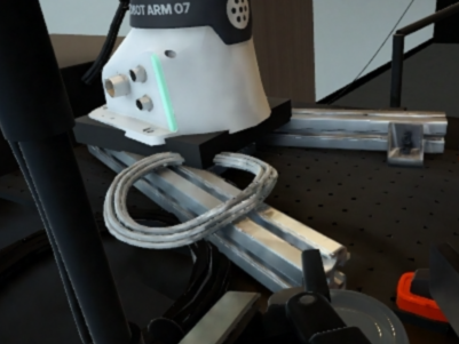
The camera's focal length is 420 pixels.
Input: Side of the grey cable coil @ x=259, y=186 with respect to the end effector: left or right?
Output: In the photo, the grey cable coil @ x=259, y=186 is found to the left of the gripper.
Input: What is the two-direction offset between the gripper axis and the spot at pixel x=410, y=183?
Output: To line the gripper up with the spot at pixel x=410, y=183 in its own frame, it should move 3.9 inches to the right and 1.5 inches down.
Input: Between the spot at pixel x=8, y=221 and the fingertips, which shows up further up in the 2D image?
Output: The spot at pixel x=8, y=221 is further up in the 2D image.
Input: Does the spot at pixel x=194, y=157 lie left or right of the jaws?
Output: In this image, the spot at pixel x=194, y=157 sits on the gripper's left.
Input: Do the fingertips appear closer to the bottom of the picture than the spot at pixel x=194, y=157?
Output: Yes.
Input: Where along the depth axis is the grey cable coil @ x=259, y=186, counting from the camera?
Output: From where the picture was taken, the grey cable coil @ x=259, y=186 is about 13.2 inches away.
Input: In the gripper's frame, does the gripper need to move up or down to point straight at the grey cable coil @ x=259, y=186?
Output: In the gripper frame, the vertical direction toward the grey cable coil @ x=259, y=186 is down.
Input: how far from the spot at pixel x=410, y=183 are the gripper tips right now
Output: Right now, the spot at pixel x=410, y=183 is 11.9 inches from the gripper tips.
